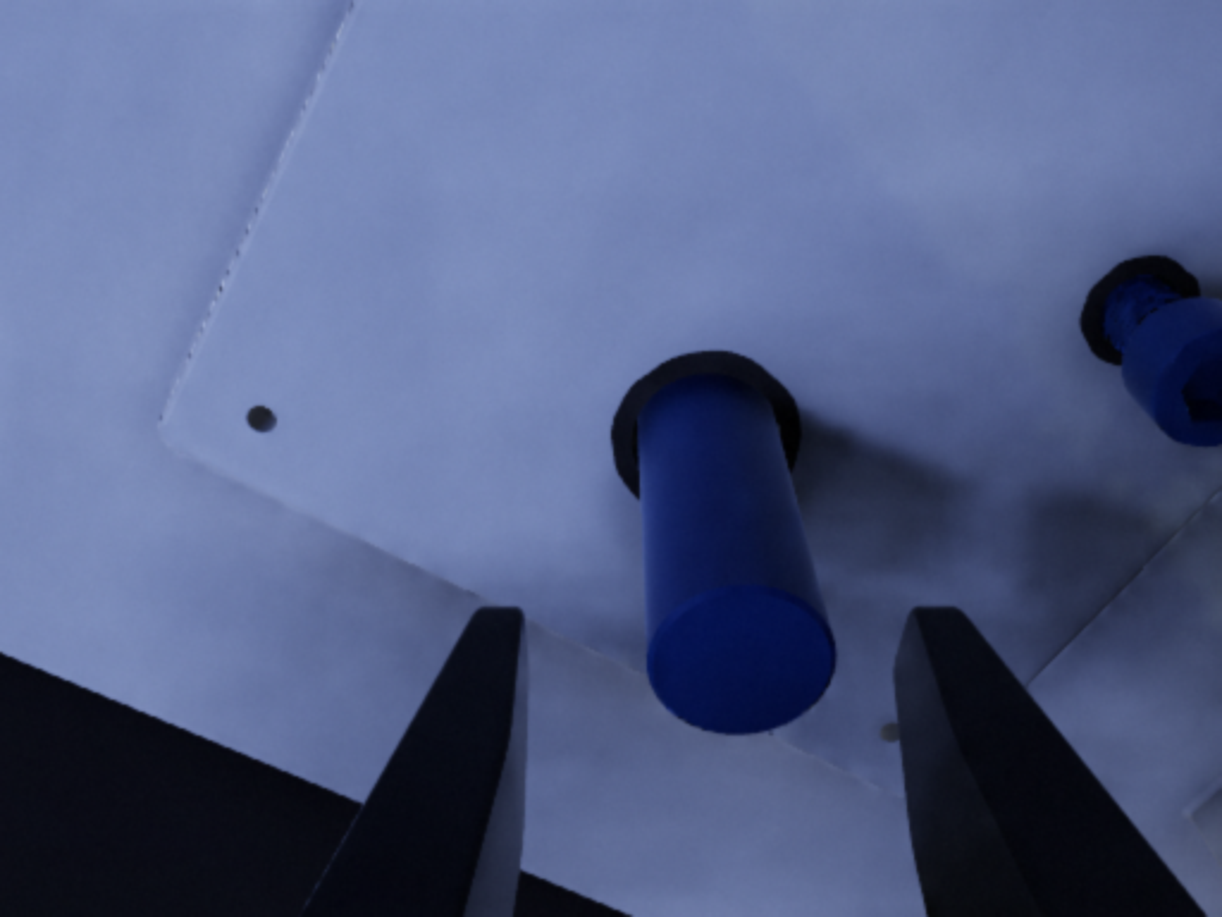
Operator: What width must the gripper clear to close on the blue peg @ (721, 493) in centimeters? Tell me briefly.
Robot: Approximately 1.5 centimetres.
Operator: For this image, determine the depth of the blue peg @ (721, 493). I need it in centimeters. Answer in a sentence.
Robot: It's about 10.6 centimetres away.
